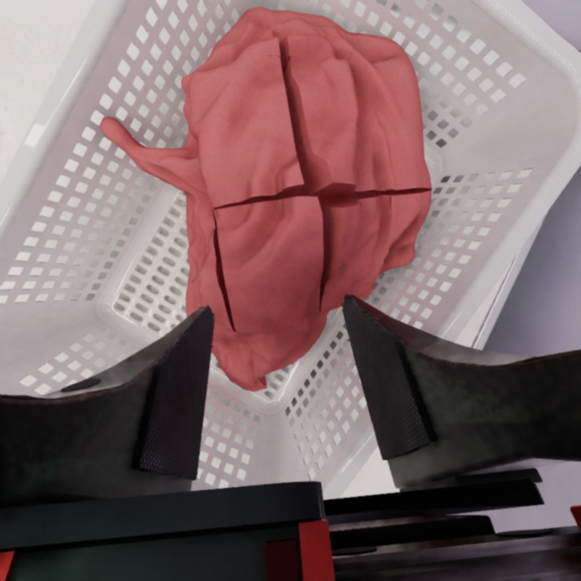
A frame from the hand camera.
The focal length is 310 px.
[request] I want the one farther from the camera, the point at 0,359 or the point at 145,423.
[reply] I think the point at 0,359.
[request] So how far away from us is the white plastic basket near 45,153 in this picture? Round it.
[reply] 17 cm.
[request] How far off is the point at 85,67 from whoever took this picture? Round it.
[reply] Around 16 cm.
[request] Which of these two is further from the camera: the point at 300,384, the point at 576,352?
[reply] My answer is the point at 300,384.
